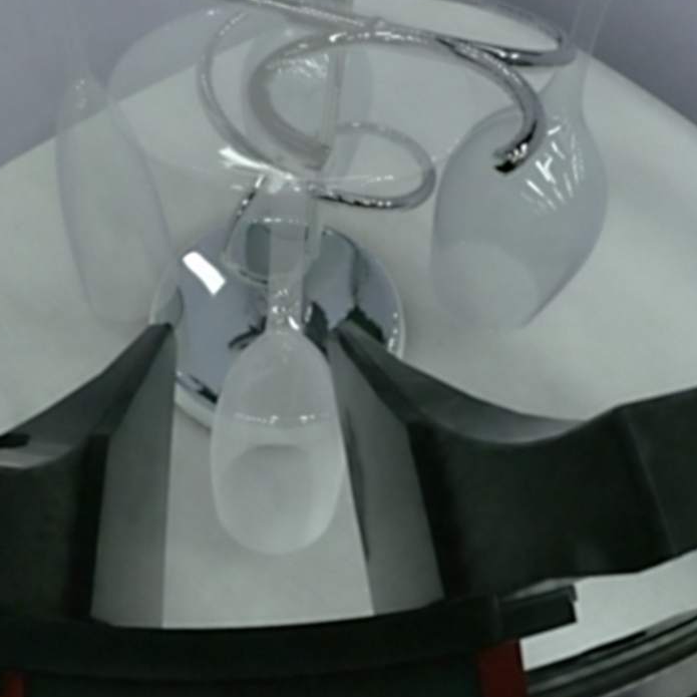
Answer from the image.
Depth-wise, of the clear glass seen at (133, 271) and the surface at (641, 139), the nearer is the clear glass seen at (133, 271).
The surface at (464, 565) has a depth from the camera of 7.1 cm.
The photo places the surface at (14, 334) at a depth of 30.4 cm.
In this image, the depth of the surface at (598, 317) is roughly 36.9 cm.
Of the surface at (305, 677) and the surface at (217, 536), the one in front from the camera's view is the surface at (305, 677).
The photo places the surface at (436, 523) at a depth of 7.8 cm.
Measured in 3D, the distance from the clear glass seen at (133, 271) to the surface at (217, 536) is 13.9 cm.
